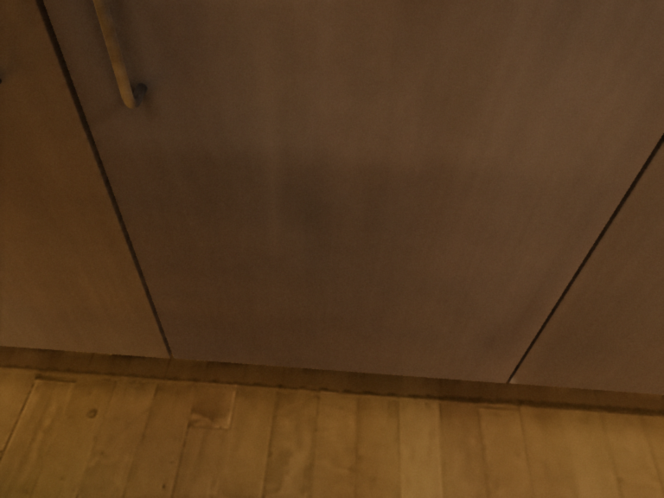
<question>Give me the depth of the surface at (108, 120).</question>
<answer>Approximately 42.0 centimetres.</answer>
<question>Estimate, in the real 3D scene, the distance from the surface at (401, 118) to the surface at (113, 344).</question>
<answer>Close to 48.4 centimetres.</answer>
<question>Tell me the distance between the camera and the surface at (162, 386).</question>
<answer>Its depth is about 78.3 centimetres.</answer>
